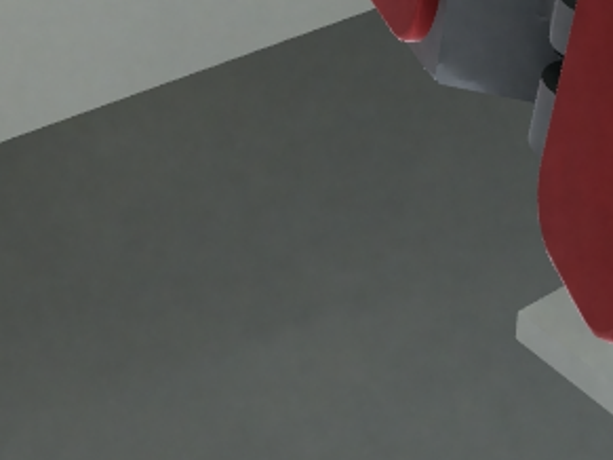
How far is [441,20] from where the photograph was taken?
115 millimetres

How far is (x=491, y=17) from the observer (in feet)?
0.37

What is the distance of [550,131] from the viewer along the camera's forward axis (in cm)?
8.4

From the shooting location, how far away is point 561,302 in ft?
3.34

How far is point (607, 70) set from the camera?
0.239 ft

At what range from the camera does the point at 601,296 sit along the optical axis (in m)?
0.07

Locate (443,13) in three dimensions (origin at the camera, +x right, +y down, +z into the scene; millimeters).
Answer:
(16, -26, 114)

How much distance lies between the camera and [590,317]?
7.7 centimetres

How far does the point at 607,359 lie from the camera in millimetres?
960

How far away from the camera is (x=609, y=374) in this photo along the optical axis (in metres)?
0.95
